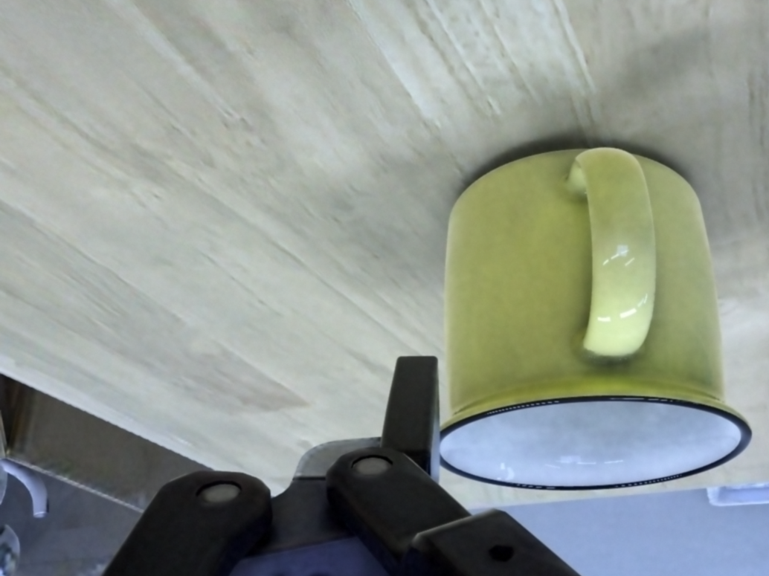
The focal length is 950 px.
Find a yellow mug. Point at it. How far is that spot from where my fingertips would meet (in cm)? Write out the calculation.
Where the fingertips would meet: at (628, 389), depth ≈ 17.7 cm
Yellow mug: at (541, 266), depth ≈ 27.1 cm
Forward = object depth - fingertip depth = 27.1 - 17.7 = 9.4 cm
Right of the fingertips ≈ -1.0 cm
Down from the fingertips ≈ -2.3 cm
Straight-line distance = √(forward² + right² + down²) = √(9.4² + (-1.0)² + (-2.3)²) = 9.7 cm
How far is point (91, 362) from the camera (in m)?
0.452
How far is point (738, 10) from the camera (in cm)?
24.3
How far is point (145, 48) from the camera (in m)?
0.253
